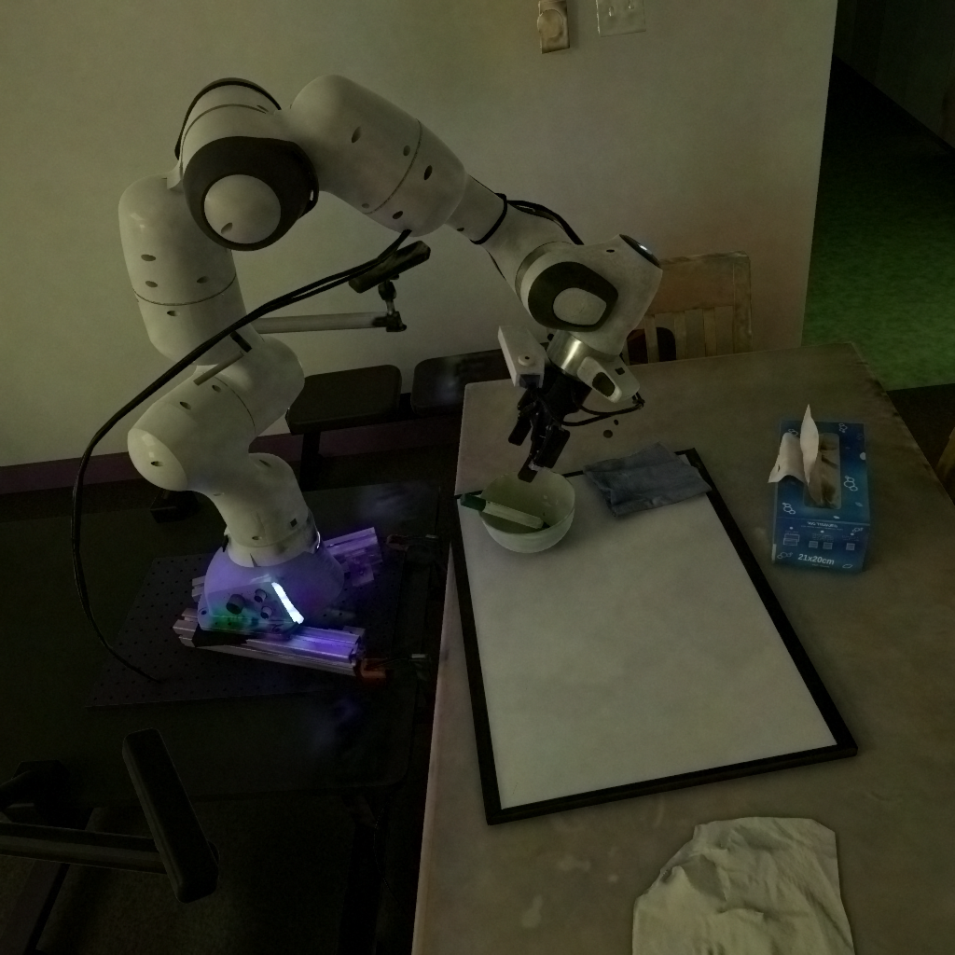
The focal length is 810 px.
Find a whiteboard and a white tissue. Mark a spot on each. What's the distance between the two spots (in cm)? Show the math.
Whiteboard: pixel (622, 641), depth ≈ 109.7 cm
White tissue: pixel (800, 458), depth ≈ 118.8 cm
Gap in the image plane ≈ 37.3 cm
Depth gap = 118.8 - 109.7 = 9.1 cm
Distance = √(gap in the image plane² + depth gap²) = √(37.3² + 9.1²) = 38.4 cm
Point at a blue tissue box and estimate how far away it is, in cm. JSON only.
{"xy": [823, 524], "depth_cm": 110.2}
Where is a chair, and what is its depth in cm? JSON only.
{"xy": [720, 273], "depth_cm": 162.8}
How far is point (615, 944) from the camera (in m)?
0.827
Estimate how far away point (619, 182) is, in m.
2.235
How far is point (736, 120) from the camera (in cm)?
212.4
